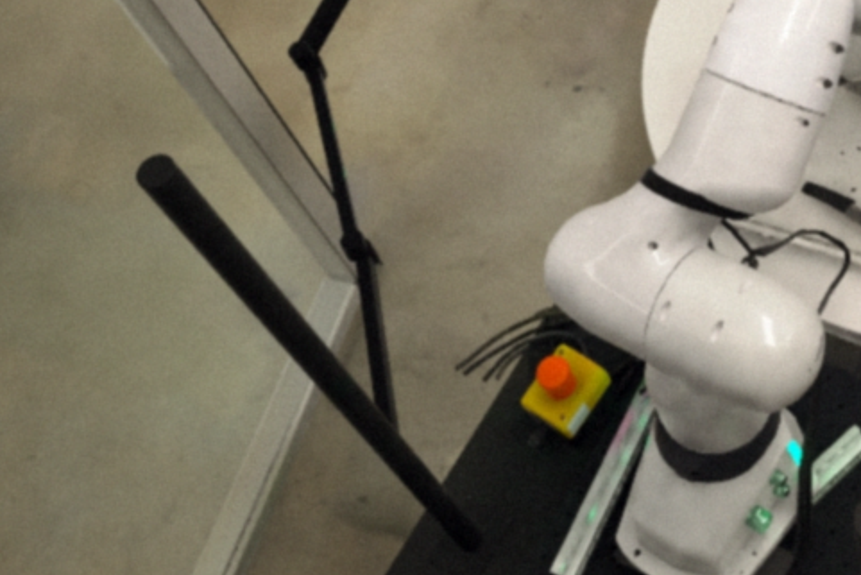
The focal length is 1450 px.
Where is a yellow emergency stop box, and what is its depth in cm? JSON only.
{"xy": [573, 427], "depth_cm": 155.6}
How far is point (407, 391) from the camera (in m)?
2.67
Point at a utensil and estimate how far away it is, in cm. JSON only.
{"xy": [835, 201], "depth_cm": 185.3}
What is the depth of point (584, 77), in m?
2.98
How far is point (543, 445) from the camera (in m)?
1.58
